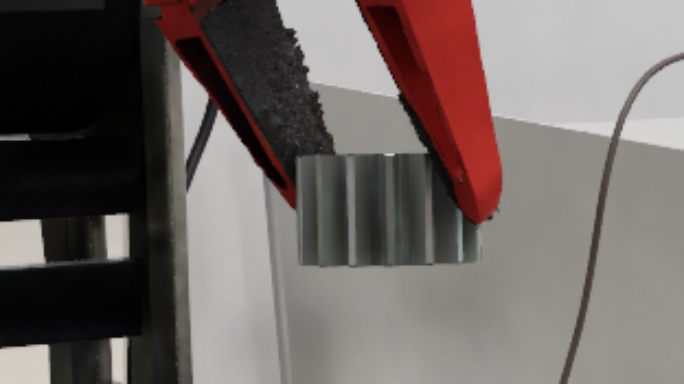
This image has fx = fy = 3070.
[INFO] lens-to-metallic planetary gear seen at (x=358, y=218) distance: 0.7 m
[INFO] the point at (x=658, y=235) distance from viewpoint: 2.4 m
[INFO] the point at (x=665, y=270) range from camera: 2.5 m
[INFO] the point at (x=386, y=189) depth value: 0.7 m
[INFO] the point at (x=571, y=246) range from camera: 2.5 m
[INFO] far object the point at (x=603, y=345) vs the point at (x=435, y=170): The point at (x=603, y=345)
[INFO] estimated 3D distance, the point at (x=603, y=345) to the metallic planetary gear seen at (x=358, y=218): 1.9 m
[INFO] spatial distance the point at (x=658, y=235) to the point at (x=386, y=189): 1.8 m
